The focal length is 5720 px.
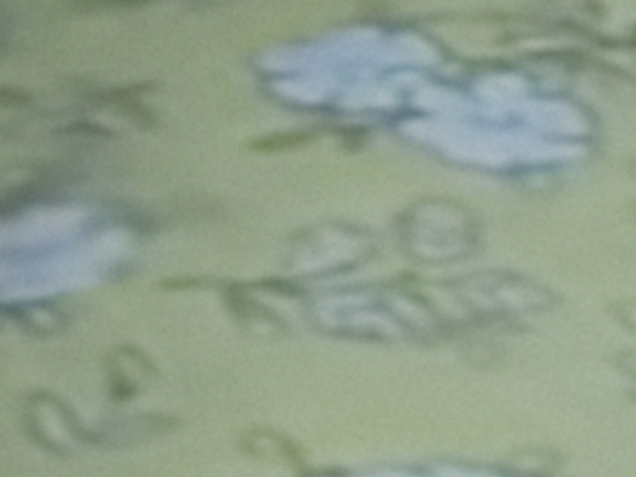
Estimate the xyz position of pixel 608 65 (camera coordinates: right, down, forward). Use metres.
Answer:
(0.030, -0.018, 0.595)

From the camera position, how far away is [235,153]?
0.573 meters

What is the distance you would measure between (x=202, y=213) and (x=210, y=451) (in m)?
0.044

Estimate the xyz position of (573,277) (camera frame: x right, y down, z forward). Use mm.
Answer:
(25, 4, 557)

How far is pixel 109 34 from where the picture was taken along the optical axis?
1.947ft

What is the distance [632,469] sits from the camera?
527 millimetres

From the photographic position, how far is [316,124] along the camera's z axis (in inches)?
22.82

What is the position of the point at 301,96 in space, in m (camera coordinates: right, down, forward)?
(-0.002, -0.015, 0.585)

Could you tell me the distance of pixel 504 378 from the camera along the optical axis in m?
0.539

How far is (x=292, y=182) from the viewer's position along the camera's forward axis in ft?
1.867

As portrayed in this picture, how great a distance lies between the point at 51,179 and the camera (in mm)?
566

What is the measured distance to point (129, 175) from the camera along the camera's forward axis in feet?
1.863

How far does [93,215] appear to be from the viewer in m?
0.560
